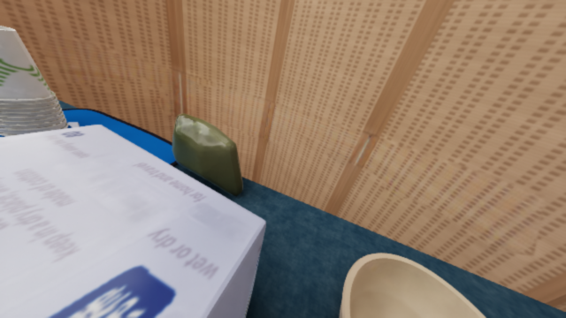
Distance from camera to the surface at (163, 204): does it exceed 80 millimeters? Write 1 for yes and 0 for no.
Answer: 1
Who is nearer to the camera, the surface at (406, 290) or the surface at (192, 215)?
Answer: surface at (192, 215)
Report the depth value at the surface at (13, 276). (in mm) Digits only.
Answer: 63
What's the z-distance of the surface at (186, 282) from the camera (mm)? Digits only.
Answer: 72
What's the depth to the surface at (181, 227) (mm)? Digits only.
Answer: 92
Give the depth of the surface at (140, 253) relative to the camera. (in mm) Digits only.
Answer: 77
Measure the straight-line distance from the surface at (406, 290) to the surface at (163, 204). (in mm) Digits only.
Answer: 220
